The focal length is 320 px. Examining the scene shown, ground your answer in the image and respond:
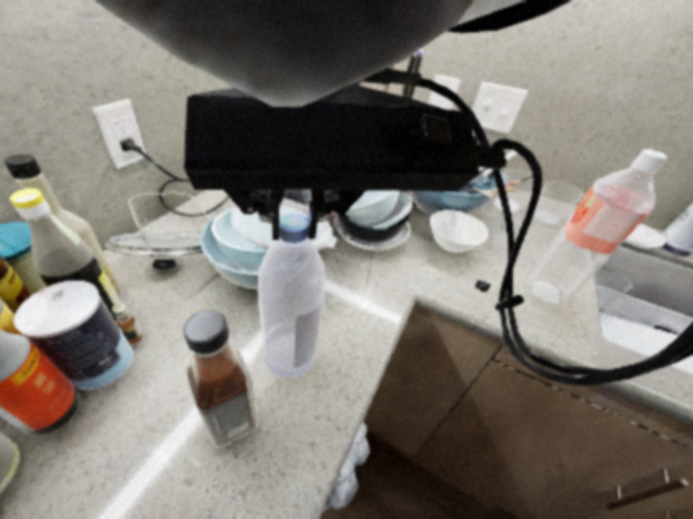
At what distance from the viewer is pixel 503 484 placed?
977mm

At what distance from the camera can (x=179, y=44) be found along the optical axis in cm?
4.5

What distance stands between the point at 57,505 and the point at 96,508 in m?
0.04

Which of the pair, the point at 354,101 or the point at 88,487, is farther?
the point at 88,487

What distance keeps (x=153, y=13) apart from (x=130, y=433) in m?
0.52

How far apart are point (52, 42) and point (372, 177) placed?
1.994ft

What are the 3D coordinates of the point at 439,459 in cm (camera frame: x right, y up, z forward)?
(29.1, -64.2, 106.8)

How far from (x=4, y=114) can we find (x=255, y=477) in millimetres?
608

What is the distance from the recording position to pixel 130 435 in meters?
0.41

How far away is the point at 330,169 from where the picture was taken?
0.461 feet

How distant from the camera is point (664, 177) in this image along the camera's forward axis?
0.91m

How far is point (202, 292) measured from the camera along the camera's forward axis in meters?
0.60

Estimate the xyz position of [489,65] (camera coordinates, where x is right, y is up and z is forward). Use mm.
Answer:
(384, 529, 917)

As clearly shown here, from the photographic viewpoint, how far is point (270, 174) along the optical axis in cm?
13.9

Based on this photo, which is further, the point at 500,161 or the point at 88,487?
the point at 88,487

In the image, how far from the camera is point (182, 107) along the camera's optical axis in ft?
2.28

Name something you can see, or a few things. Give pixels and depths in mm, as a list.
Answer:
- large clear bottle [570, 265]: 629 mm
- water bottle [281, 297]: 350 mm
- cabinet door [581, 469]: 789 mm

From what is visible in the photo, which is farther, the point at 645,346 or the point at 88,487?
the point at 645,346
